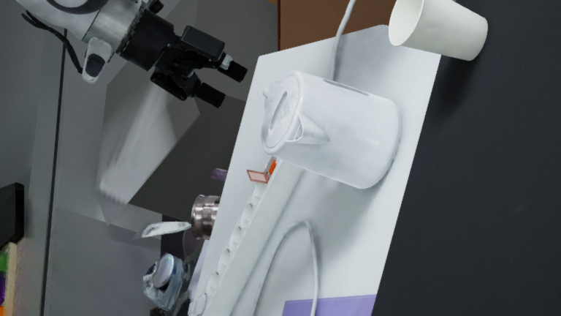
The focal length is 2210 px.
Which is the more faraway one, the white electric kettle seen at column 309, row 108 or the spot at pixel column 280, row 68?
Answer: The spot at pixel column 280, row 68.
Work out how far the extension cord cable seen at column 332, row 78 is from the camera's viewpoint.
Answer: 334cm.
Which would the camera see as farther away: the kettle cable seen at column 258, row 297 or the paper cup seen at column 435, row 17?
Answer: The kettle cable.
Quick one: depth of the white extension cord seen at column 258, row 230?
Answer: 337cm.
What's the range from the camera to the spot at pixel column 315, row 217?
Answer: 325cm.
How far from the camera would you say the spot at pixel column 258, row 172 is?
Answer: 337cm.
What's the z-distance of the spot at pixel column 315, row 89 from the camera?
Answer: 302cm.
